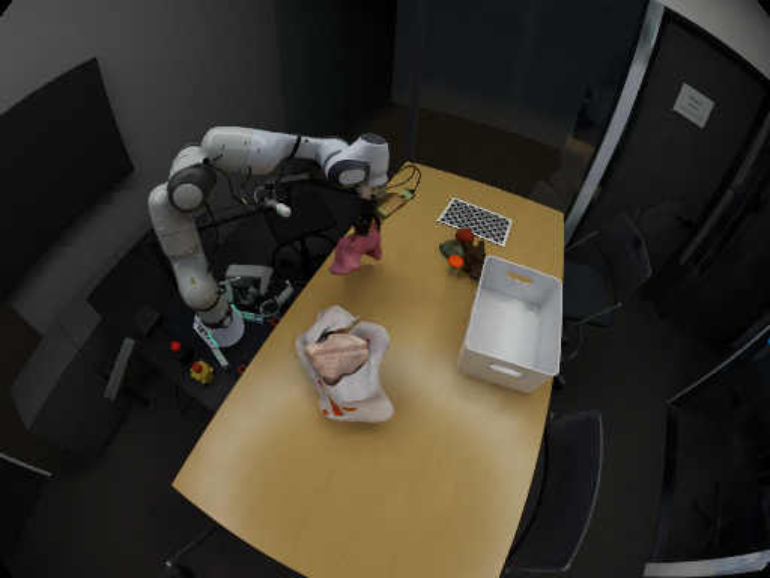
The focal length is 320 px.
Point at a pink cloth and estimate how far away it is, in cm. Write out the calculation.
Position in the image: (349, 258)
Opposite edges: (333, 260), (380, 240)
Apparent span = √((380 - 333)² + (260 - 240)²) = 51 px
Physical span ≈ 16.5 cm
Distance from the camera = focal length · physical span / apparent span = 320 · 16.5 / 51 = 103.5 cm
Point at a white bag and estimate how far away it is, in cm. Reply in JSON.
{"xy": [363, 389], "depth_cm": 74.6}
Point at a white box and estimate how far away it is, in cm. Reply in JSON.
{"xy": [530, 319], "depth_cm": 109.1}
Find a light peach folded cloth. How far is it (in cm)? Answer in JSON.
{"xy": [324, 355], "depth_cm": 84.4}
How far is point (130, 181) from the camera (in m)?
1.571
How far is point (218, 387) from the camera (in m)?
1.019
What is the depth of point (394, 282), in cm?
117.4
